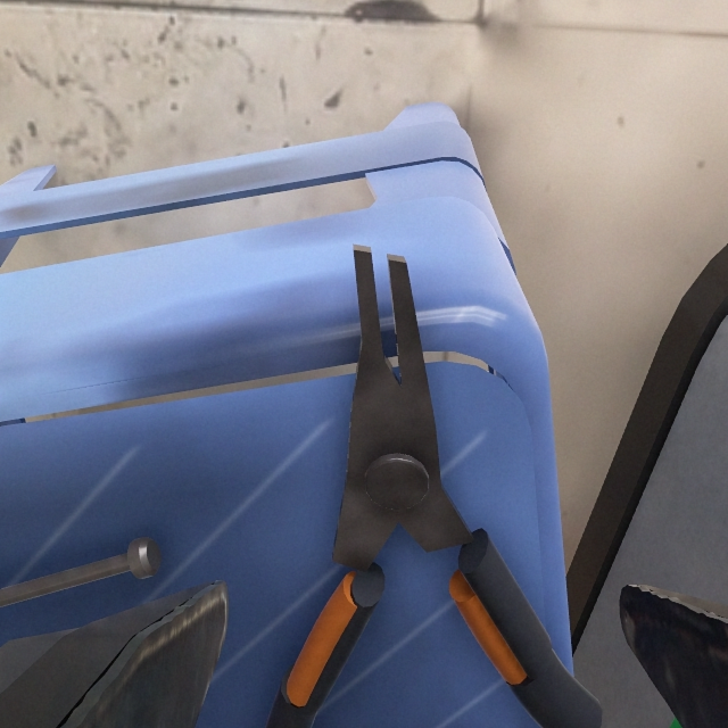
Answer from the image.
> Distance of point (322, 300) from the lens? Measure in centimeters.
Point (322, 300) sits about 12.9 centimeters away.
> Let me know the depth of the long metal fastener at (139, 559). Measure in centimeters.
12.4 centimeters, roughly.
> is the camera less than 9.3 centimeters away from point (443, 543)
No.
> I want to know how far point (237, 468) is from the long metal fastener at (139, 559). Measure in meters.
roughly 0.026 meters
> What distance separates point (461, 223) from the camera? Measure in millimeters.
About 161 millimeters.
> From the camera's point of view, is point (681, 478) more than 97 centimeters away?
No.
